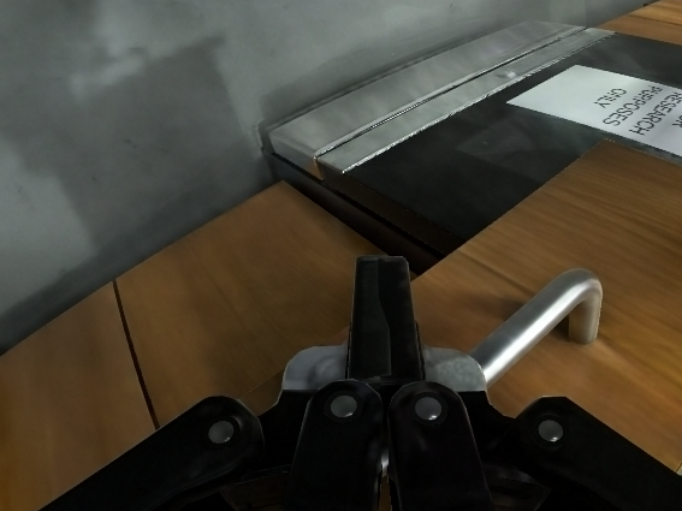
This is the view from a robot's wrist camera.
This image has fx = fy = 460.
Q1. depth from camera for the point at (322,11)
No need to be exact. Don't use digits.
A1. eighty centimetres

Q2. How distant is the point at (209,46) from the point at (256,70)? No need to be exact. Don't use digits.
A2. ten centimetres

Q3. Quick one: depth of the point at (475,393)? No need to be exact. Don't use digits.
A3. seven centimetres

Q4. depth of the point at (78,325)
No need to be exact. Don't use digits.
A4. sixty-four centimetres

Q5. As seen in the photo, which lies farther from the camera: the point at (288,154) or the point at (478,302)?
A5. the point at (288,154)

Q6. What is the Euclidean distance between the point at (322,11) and the point at (478,302)? No need to be exact. Don't use digits.
A6. eighty-two centimetres

Q7. So how far away from us is the point at (209,46) in this picture? No need to be exact. Don't use digits.
A7. seventy-three centimetres

